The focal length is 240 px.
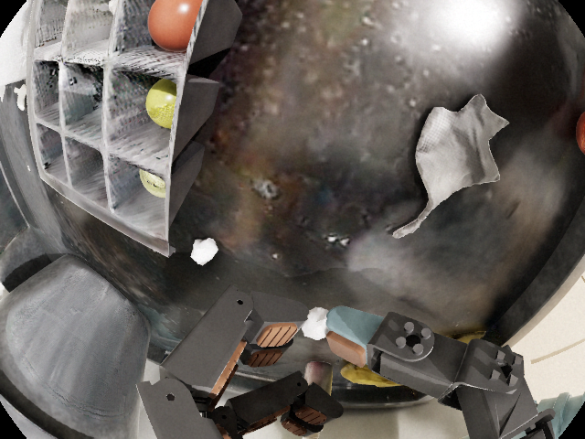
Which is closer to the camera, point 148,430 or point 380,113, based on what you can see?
point 380,113

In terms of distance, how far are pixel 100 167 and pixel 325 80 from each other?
0.098m

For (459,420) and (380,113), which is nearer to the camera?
(380,113)

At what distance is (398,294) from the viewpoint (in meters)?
0.130

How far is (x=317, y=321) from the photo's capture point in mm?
95

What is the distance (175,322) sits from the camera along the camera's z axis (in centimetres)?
21.0

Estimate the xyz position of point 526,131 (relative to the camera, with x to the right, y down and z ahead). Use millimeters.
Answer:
(102, -38, 62)

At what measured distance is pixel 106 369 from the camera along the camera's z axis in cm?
13.3

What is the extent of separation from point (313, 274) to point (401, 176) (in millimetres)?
72

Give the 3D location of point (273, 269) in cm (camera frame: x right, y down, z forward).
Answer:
(-1.1, 2.8, 13.1)

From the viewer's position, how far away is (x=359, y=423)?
228 millimetres

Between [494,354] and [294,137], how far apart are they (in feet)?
0.355

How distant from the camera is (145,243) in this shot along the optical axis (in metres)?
0.076

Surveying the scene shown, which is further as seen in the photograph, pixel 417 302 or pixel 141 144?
pixel 417 302

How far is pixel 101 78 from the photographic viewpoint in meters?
0.056

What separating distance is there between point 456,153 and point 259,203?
85 millimetres

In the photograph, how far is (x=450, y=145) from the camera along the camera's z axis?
0.071m
